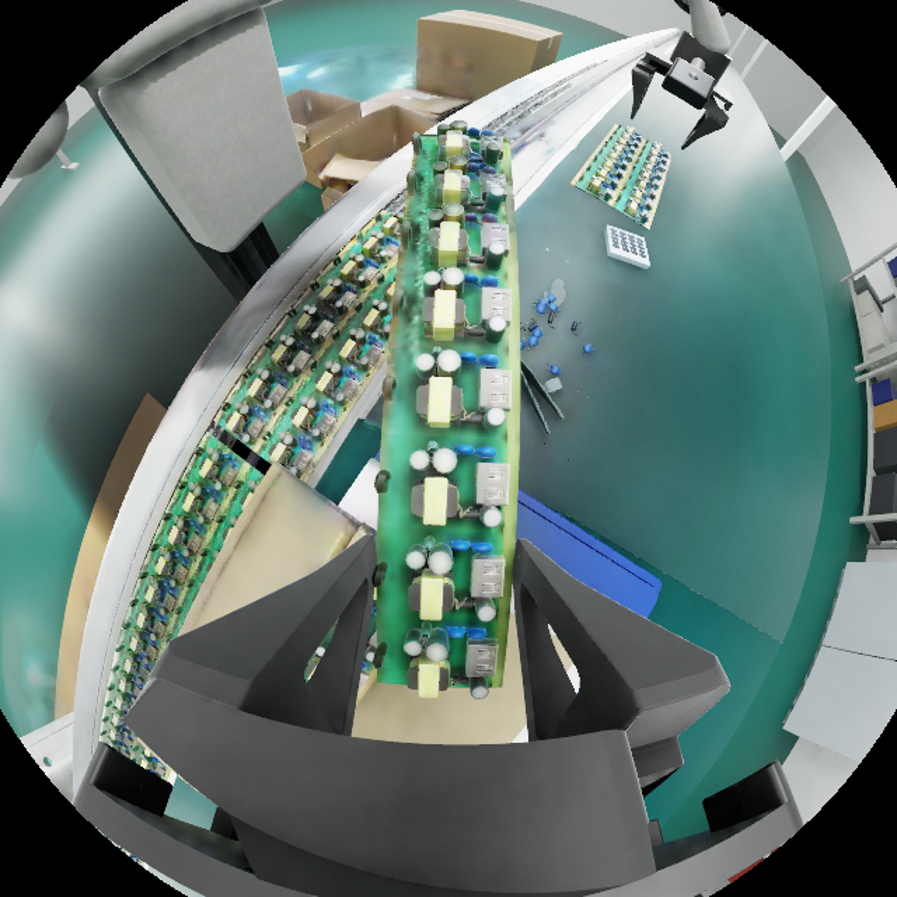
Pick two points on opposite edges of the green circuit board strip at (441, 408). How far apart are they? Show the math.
True span ~ 4.6 cm
Opposite edges: (382, 406), (519, 411)
Span in the image = sqrt((519 - 382)**2 + (411 - 406)**2) = 137 px
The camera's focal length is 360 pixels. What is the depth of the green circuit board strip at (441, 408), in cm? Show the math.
Distance = focal length * true span / span in the image = 360 * 4.6 / 137 = 12.1 cm
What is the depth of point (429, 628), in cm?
10.8
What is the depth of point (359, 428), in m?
0.237
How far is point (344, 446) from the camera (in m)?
0.234
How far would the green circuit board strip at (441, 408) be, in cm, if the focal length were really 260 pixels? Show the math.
Distance = focal length * true span / span in the image = 260 * 4.6 / 137 = 8.7 cm
